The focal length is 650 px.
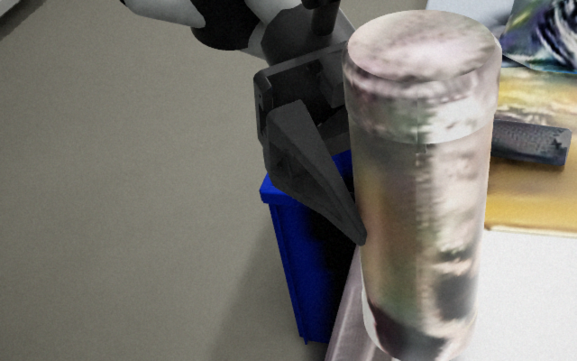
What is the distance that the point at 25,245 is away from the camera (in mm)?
1672

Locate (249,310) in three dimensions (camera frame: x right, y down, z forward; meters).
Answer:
(-0.084, 0.280, 1.406)

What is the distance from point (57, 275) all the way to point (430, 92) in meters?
1.48

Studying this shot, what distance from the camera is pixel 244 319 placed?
4.560 feet

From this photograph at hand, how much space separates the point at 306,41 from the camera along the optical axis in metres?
0.38

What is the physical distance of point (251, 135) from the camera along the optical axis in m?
1.88

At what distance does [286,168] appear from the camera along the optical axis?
37.5cm

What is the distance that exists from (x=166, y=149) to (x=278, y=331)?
2.463 ft

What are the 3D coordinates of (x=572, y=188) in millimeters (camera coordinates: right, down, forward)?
(221, 6, 510)

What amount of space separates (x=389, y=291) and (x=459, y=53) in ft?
0.44

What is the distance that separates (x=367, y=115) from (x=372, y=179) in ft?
0.12

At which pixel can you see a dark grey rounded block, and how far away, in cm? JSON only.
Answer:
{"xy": [521, 142], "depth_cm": 52.8}

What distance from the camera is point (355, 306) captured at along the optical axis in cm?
44.4

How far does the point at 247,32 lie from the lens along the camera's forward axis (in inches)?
16.79

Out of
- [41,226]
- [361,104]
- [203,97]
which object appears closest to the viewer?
[361,104]

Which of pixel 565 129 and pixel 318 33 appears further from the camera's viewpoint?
pixel 565 129

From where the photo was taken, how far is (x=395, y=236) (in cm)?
31.4

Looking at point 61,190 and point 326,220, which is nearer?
point 326,220
